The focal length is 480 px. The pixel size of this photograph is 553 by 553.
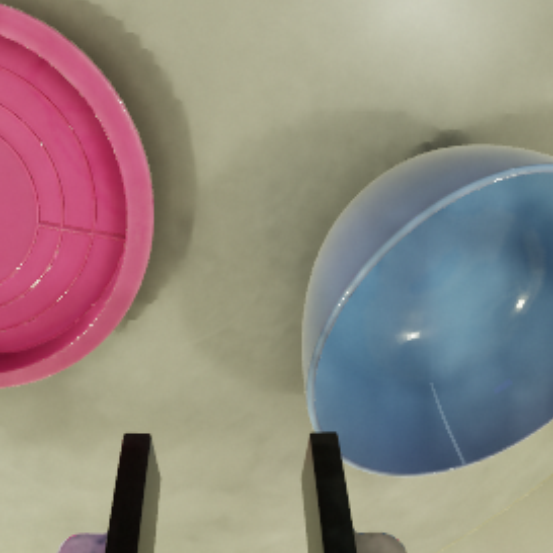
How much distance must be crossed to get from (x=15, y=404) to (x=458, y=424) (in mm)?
236

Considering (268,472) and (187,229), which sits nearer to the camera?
(187,229)

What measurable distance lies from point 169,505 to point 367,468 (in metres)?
0.18

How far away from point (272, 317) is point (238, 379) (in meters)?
0.04

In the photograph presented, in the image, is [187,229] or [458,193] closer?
[458,193]

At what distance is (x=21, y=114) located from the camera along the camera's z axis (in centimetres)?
15.1

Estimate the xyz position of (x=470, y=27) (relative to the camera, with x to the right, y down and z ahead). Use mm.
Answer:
(79, -103, 167)

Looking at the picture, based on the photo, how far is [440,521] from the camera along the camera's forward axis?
408 millimetres

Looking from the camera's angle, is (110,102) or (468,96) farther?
(468,96)

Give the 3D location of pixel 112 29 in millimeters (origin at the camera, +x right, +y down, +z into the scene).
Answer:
(-54, -88, 146)

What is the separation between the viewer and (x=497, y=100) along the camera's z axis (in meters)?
0.19

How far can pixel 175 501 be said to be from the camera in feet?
0.99

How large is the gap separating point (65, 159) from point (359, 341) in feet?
0.50

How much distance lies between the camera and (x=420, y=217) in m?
0.12

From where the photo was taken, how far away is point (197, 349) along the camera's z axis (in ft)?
0.76

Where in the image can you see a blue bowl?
(539, 258)

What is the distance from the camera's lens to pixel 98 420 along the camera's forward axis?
245mm

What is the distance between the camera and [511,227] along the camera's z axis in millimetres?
208
